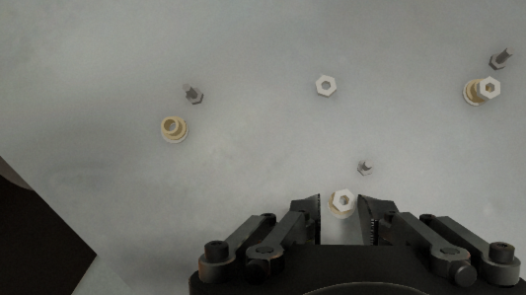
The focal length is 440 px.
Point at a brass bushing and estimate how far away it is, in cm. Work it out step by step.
Pixel: (165, 126)
Endpoints: (161, 128), (186, 128)
Size in the image = 186 - 161 = 25 px
Physical size ≈ 1.4 cm
Distance from the camera = focal length · physical size / size in the image = 440 · 1.4 / 25 = 24.6 cm
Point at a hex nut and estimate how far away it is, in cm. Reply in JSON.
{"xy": [331, 81], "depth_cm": 25.7}
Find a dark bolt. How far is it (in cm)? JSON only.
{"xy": [501, 57], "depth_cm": 25.1}
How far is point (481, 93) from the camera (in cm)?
24.4
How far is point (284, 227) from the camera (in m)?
0.14
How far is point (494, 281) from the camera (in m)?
0.12
